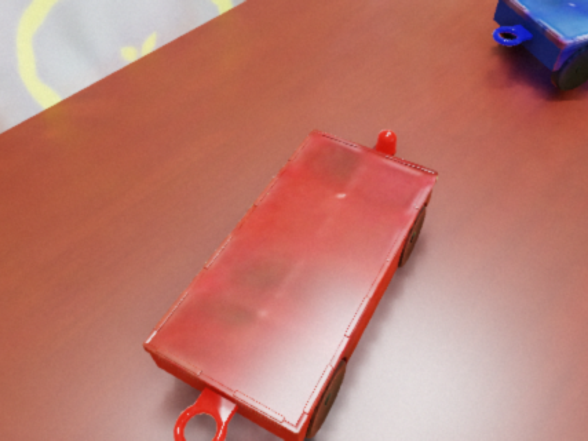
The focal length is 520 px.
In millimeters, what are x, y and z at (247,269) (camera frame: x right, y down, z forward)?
(-21, 22, 234)

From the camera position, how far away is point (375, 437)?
0.228 meters

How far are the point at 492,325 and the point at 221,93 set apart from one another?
0.249m

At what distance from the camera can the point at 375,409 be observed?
23.6 cm

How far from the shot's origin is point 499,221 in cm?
30.0

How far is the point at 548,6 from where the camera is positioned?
0.362 m

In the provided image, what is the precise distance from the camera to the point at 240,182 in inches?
12.93

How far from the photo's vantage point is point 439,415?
23.3cm

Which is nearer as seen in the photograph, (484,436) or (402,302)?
(484,436)

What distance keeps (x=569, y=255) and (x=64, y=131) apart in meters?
0.335

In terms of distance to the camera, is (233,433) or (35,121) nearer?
(233,433)

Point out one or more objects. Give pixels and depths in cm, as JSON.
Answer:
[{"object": "red carriage", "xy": [365, 215], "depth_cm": 25.0}]

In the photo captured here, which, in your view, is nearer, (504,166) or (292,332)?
(292,332)

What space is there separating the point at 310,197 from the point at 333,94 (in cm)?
14.7

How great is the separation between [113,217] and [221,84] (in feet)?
0.454

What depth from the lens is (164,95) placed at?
0.387 m

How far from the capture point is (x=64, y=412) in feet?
0.793

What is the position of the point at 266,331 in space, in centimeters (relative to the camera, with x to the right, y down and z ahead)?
(-1.1, 4.6, 21.4)
